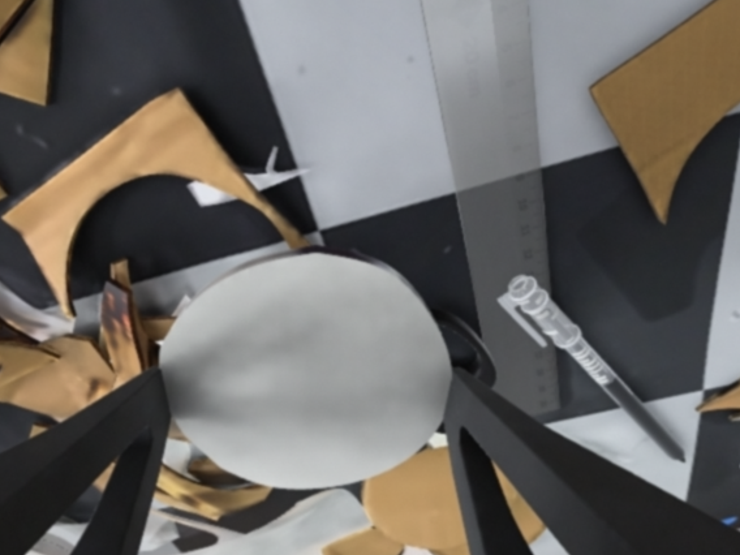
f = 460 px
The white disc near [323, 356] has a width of 2.7 inches.
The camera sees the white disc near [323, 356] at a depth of 4.3 inches.
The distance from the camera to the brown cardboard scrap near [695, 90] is 5.4 inches.
